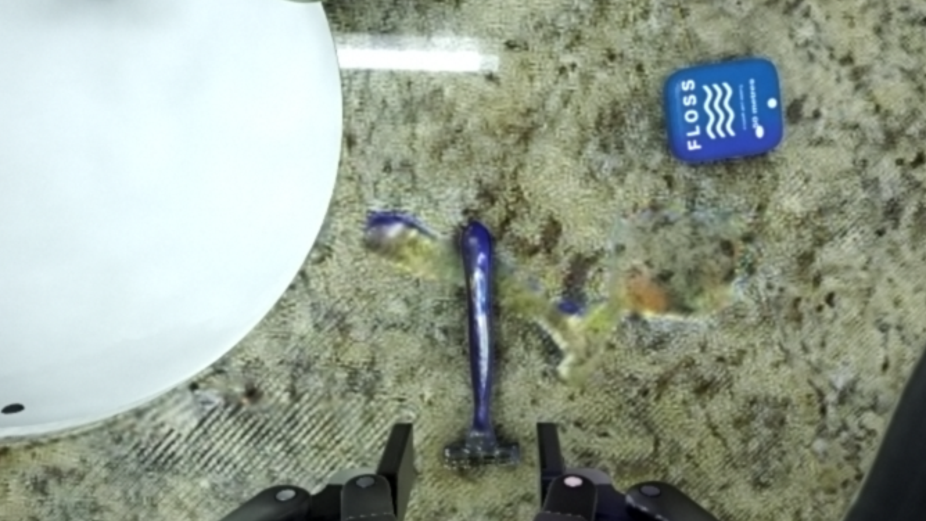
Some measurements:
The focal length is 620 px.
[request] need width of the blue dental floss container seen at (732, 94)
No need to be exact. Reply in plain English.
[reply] A gripper closing on the blue dental floss container seen at (732, 94) needs an opening of about 5 centimetres.
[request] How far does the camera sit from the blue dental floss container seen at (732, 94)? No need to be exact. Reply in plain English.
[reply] The estimated depth of the blue dental floss container seen at (732, 94) from the camera is 29 centimetres.
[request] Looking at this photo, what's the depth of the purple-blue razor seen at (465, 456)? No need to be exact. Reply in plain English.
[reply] Seen from the camera, the purple-blue razor seen at (465, 456) lies at a depth of 31 centimetres.
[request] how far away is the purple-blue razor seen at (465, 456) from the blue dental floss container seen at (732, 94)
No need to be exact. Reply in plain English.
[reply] Measured in 3D, the distance from the blue dental floss container seen at (732, 94) to the purple-blue razor seen at (465, 456) is 22 centimetres.
